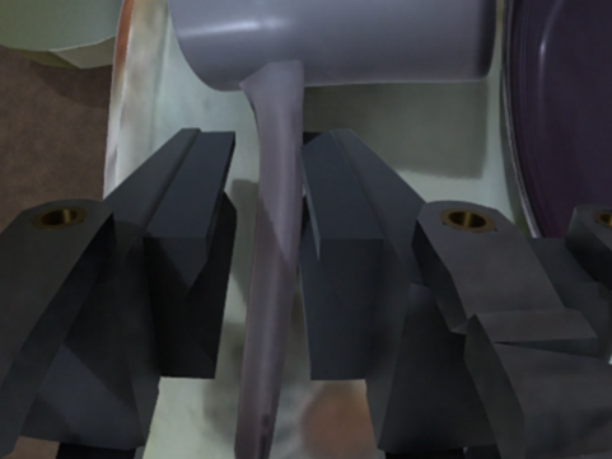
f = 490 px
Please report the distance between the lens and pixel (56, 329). about 1.3 inches
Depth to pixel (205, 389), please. about 5.4 inches
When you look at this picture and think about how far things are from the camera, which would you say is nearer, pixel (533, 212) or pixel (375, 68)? pixel (375, 68)
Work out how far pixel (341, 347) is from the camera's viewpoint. about 2.5 inches
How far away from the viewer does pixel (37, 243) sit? about 1.6 inches
